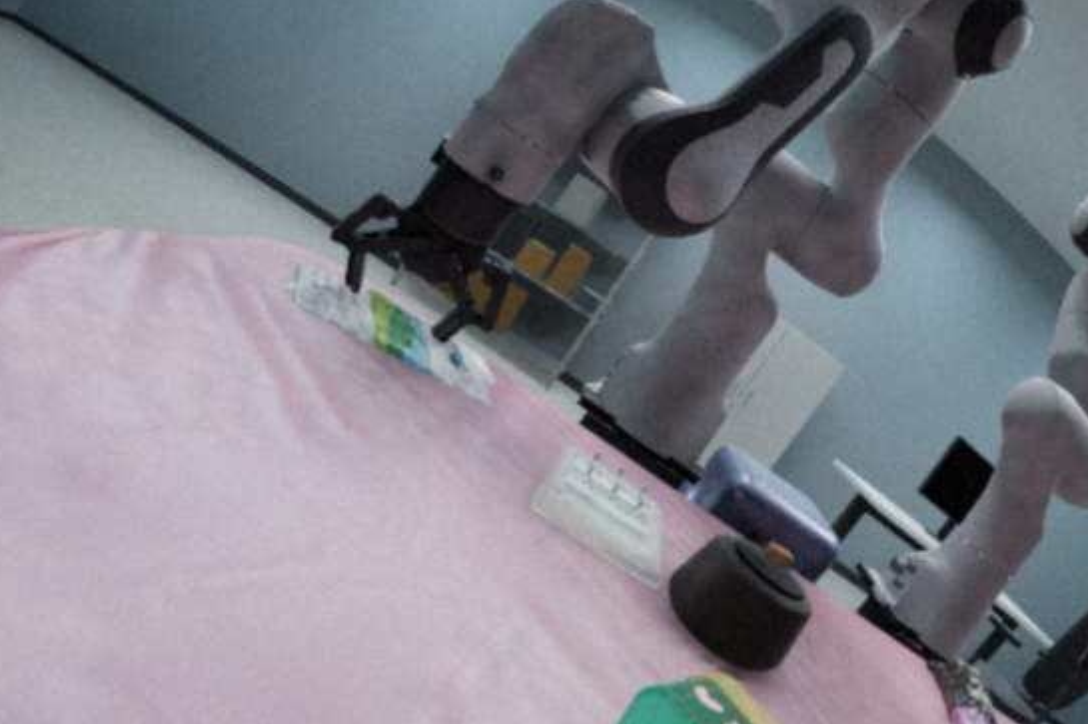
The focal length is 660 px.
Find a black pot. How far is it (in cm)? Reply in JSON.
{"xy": [735, 623], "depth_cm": 38.3}
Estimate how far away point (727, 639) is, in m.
0.384
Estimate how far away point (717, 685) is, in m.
0.203
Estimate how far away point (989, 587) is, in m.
0.760
